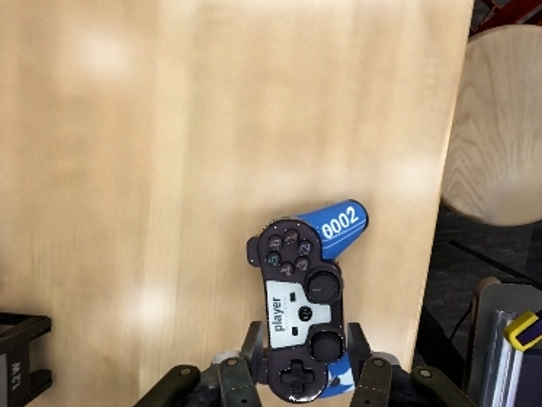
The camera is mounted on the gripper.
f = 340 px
(1) How far is pixel [510, 121] beyond pixel [138, 0] as seen from the camera, in cm? No need to be exact.
Solution: 26 cm
(2) Are the camera and pixel [119, 148] separated by more than 50 cm? Answer yes or no.
Solution: no
(3) What distance separates pixel [192, 327] from the camera, in cm? No need to be exact.
Solution: 30 cm
(4) the depth at pixel [225, 186], in cm? No need to be exact.
Solution: 29 cm
(5) How far is pixel [7, 182] from me, looking through this camera, in cm? No need to be exact.
Solution: 30 cm
